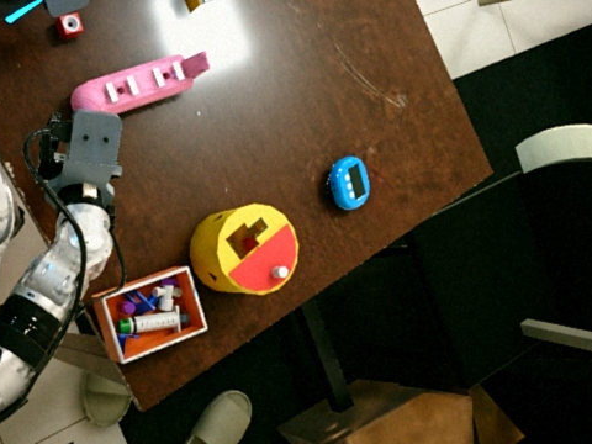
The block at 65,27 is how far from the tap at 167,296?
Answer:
36.9cm
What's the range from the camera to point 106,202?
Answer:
83.5cm
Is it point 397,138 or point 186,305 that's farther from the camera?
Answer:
point 397,138
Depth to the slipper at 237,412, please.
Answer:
180.7cm
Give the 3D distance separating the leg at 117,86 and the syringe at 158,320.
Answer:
30.7cm
